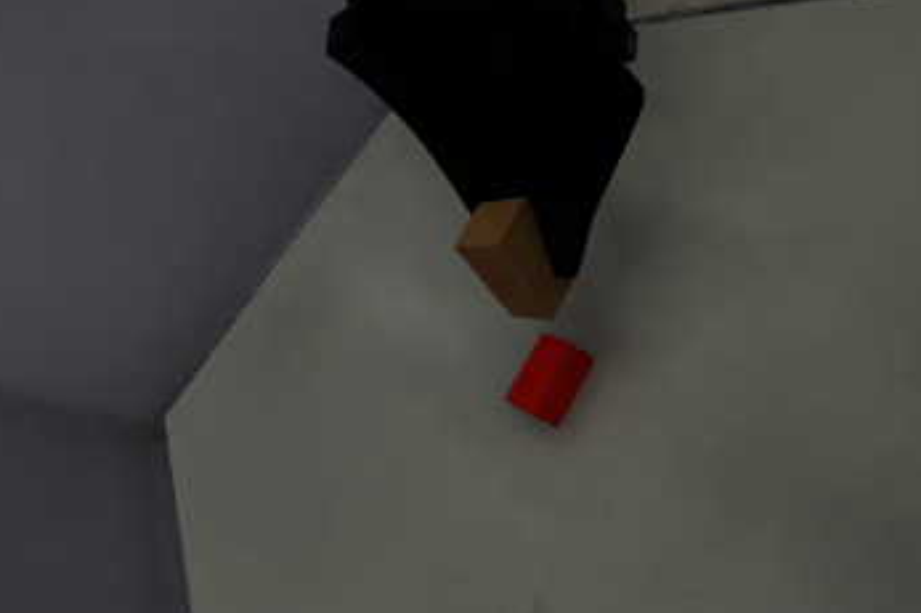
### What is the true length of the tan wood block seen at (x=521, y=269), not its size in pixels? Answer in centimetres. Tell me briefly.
About 5.7 centimetres.

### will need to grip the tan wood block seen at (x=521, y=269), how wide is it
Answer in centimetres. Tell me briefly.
3.1 centimetres or so.

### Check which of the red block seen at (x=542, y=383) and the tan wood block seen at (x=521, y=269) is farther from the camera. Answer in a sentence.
The more distant is the red block.

